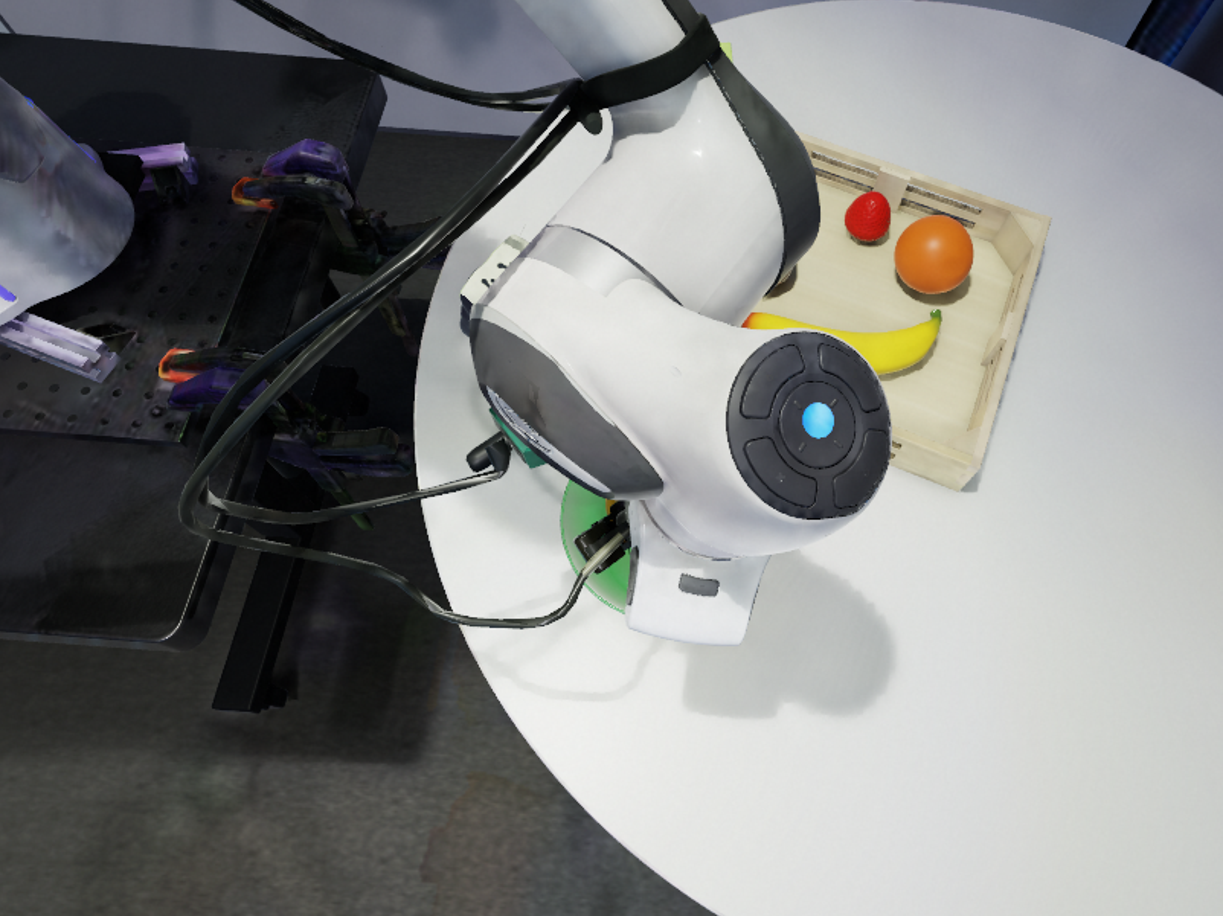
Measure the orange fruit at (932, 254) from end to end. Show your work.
Real size ≈ 7.1 cm
Endpoints: (893, 254), (974, 254)
Size in pixels = 974 − 893 = 81 px
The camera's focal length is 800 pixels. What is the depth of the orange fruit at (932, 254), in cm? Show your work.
Depth = focal length × real size / size in pixels = 800 × 7.1 / 81 = 70.1 cm
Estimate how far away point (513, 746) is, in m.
1.264
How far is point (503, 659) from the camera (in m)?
0.606
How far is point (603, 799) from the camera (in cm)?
56.6
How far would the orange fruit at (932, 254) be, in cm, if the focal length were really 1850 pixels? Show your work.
Depth = focal length × real size / size in pixels = 1850 × 7.1 / 81 = 162.2 cm
